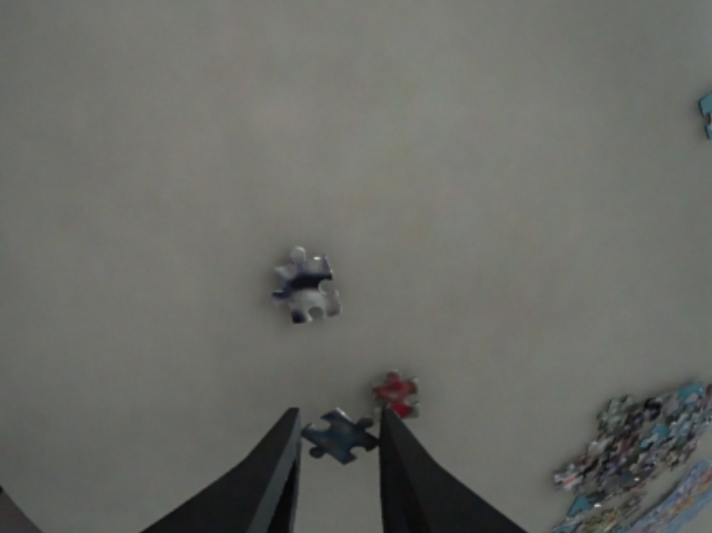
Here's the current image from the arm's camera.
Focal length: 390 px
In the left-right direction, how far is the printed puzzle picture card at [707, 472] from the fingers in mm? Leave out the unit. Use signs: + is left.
-290
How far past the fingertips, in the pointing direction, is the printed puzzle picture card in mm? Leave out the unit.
26
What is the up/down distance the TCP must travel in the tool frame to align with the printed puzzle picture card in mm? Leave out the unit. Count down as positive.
120
